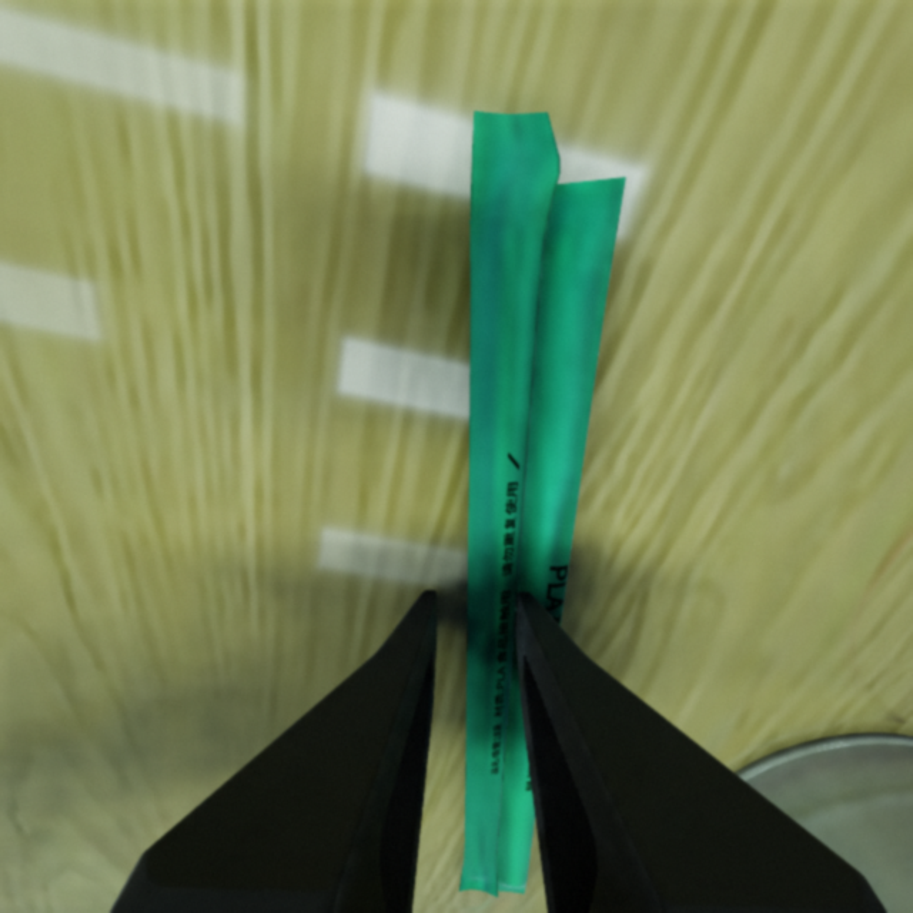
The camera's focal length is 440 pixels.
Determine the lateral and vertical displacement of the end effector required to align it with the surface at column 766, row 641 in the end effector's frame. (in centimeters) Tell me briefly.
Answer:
8.2 centimetres to the right and 1.5 centimetres down.
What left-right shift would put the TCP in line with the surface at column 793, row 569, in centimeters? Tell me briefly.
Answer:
Approximately 8.1 centimetres to the right.
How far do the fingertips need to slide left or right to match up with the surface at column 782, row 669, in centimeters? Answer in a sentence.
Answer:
It's 9.0 centimetres to the right.
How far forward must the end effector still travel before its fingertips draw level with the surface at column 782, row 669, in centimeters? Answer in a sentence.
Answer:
The surface at column 782, row 669 is 0.6 centimetres ahead.
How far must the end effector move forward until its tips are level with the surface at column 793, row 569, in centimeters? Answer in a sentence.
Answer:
That'd be 0.5 centimetres.
